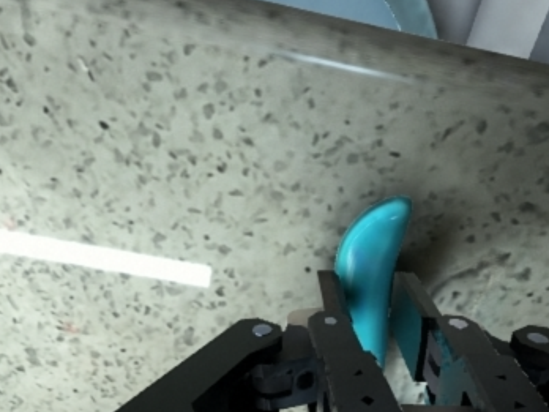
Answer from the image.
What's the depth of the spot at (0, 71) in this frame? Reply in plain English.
The spot at (0, 71) appears at a camera distance of 148mm.

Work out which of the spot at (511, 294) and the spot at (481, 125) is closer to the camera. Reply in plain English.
Comparing the spot at (511, 294) and the spot at (481, 125), the smaller distance from the camera belongs to the spot at (481, 125).

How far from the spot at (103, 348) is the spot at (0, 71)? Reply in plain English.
The distance of the spot at (0, 71) from the spot at (103, 348) is about 108mm.

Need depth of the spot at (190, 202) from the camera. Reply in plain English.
The spot at (190, 202) is at a depth of 162mm.

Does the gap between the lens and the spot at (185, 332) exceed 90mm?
Yes.

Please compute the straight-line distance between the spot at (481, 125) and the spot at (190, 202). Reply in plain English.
The Euclidean distance from the spot at (481, 125) to the spot at (190, 202) measures 100mm.

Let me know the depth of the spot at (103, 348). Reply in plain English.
Seen from the camera, the spot at (103, 348) lies at a depth of 187mm.

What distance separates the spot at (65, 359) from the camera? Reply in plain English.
The camera depth at the spot at (65, 359) is 190mm.

